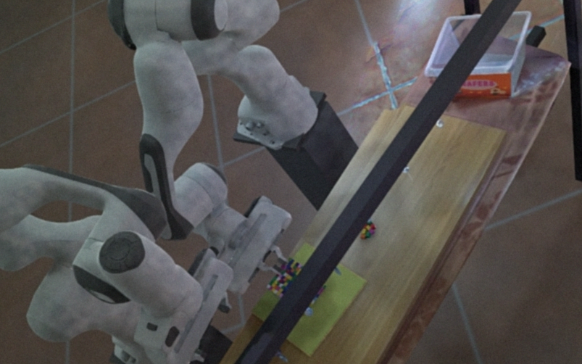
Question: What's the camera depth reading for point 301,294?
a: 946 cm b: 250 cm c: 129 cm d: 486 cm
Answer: c: 129 cm

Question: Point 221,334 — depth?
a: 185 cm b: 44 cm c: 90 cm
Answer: a: 185 cm

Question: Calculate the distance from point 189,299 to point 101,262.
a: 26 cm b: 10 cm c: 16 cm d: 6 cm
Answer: c: 16 cm

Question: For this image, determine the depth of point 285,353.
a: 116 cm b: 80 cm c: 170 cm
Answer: c: 170 cm

